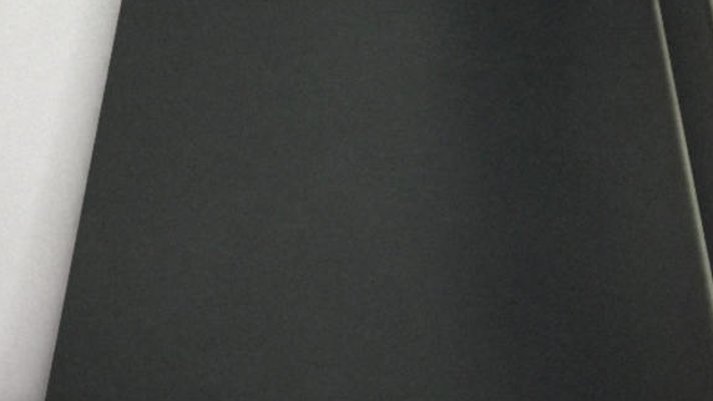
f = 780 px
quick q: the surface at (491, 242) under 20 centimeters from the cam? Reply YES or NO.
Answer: YES
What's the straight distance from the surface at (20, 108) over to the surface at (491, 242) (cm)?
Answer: The distance separating the surface at (20, 108) and the surface at (491, 242) is roughly 8.2 centimeters.
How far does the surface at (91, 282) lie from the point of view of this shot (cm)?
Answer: The estimated depth of the surface at (91, 282) from the camera is 11.4 centimeters.
